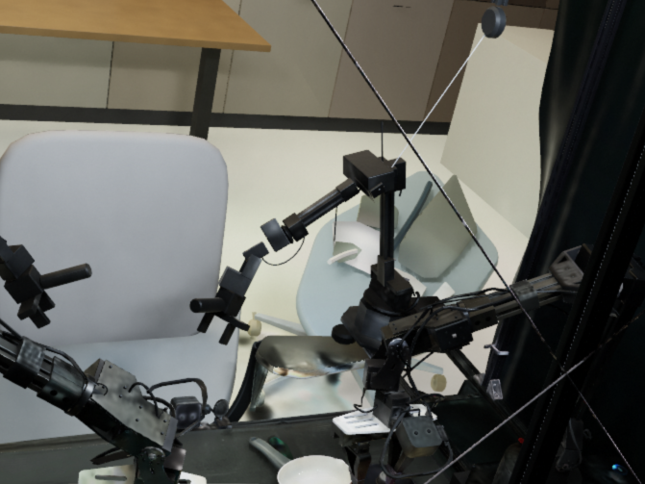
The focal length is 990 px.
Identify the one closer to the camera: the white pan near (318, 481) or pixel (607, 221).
Looks like pixel (607, 221).
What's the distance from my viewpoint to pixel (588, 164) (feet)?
The depth is 5.3 feet.
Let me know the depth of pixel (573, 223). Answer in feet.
Estimated at 5.4 feet.
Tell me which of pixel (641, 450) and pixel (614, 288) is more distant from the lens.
Pixel (641, 450) is deeper.
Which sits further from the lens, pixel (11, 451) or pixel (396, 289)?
Pixel (396, 289) is farther.
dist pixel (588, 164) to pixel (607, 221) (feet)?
About 3.2 feet apart.
